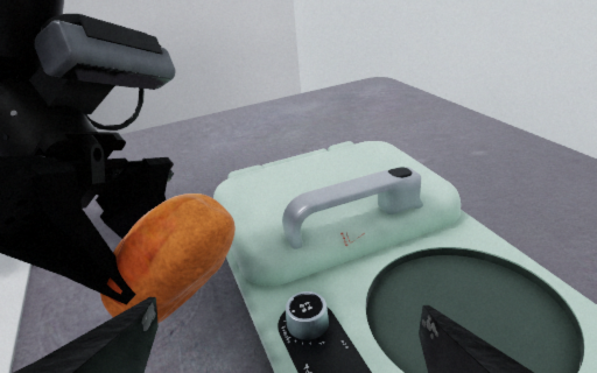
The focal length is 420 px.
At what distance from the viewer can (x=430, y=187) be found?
0.439 metres

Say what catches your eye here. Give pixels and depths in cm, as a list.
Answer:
- orange brown food (195, 226): 22.1 cm

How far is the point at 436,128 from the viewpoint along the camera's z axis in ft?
2.529

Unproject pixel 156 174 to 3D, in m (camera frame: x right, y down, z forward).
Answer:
(-0.097, -0.008, 0.289)

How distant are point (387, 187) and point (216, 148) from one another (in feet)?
1.526

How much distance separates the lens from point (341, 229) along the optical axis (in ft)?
1.287

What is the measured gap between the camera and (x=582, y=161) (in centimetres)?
62.7

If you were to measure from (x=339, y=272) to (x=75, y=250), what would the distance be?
0.224 metres

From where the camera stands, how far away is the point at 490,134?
0.731 m

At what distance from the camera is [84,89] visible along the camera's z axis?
0.270m

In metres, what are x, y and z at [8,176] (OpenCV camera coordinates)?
(-0.143, -0.005, 0.207)

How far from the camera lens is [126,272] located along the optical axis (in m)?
0.229

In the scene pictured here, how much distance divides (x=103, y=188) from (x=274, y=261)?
153mm

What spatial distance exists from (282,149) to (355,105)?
9.64 inches

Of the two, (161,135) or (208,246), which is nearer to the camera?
(208,246)

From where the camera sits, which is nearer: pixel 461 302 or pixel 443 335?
pixel 443 335

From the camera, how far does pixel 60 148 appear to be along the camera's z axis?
0.243 metres

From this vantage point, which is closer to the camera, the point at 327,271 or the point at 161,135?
the point at 327,271
